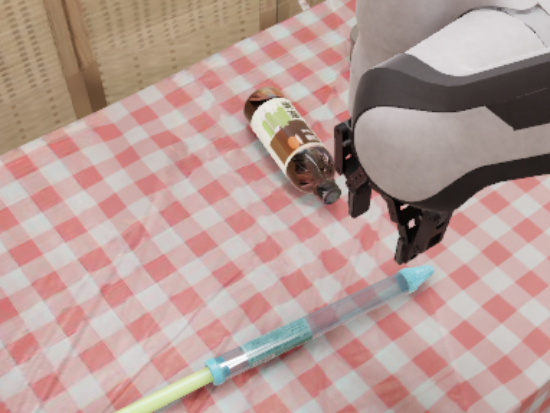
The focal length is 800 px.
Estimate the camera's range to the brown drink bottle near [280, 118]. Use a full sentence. From the look of it, the brown drink bottle near [280, 118] is 1.086 meters from the camera.
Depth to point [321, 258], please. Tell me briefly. Point [321, 258] has a depth from the camera of 1.013 meters.
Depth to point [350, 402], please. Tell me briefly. The image puts point [350, 402] at a depth of 0.879 meters.
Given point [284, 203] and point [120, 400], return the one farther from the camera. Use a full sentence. Of the pair point [284, 203] and point [120, 400], the one farther out is point [284, 203].
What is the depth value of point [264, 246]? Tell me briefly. The depth of point [264, 246] is 1.026 meters.
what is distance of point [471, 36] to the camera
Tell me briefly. The camera's distance to point [471, 36] comes out to 0.480 meters.
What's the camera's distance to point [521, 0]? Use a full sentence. In this image, the depth of point [521, 0] is roughly 0.495 meters.
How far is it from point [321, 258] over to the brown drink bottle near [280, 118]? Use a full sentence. A straight line from point [321, 258] to the brown drink bottle near [280, 118] would be 0.204 meters long.
